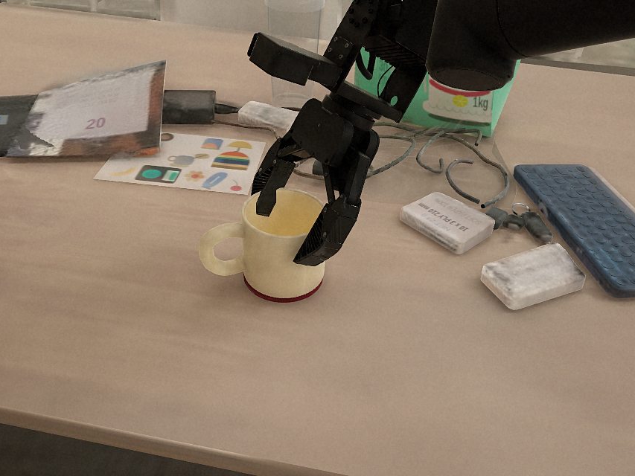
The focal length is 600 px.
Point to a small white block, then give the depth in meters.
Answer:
[505, 278], 0.669 meters

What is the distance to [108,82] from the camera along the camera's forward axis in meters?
1.002

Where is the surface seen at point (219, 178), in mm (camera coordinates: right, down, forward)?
(-138, -83, 841)

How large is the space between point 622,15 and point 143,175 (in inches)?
25.07

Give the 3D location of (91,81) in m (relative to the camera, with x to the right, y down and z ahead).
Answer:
(-0.383, -0.265, 1.012)

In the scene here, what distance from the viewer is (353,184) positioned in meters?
0.569

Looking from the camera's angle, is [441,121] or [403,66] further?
[441,121]

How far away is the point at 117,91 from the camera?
978mm

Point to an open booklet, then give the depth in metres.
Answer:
(109, 119), 0.925 metres

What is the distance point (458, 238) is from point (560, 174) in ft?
0.838

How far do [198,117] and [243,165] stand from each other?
0.494 feet

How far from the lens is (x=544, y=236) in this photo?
29.65 inches

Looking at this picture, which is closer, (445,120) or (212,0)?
(445,120)

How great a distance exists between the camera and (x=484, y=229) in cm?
74.5

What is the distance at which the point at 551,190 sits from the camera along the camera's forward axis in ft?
2.743

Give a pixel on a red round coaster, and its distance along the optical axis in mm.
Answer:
(290,299), 650 mm

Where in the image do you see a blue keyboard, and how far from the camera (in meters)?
(617, 244), 0.743 meters

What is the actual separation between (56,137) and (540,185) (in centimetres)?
71.0

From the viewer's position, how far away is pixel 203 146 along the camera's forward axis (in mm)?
912

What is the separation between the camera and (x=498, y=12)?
447 millimetres

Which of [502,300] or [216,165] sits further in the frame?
[216,165]

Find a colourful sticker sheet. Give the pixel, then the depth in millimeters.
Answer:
[220, 164], 872 millimeters

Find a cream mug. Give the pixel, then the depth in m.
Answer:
[269,242], 0.604 m
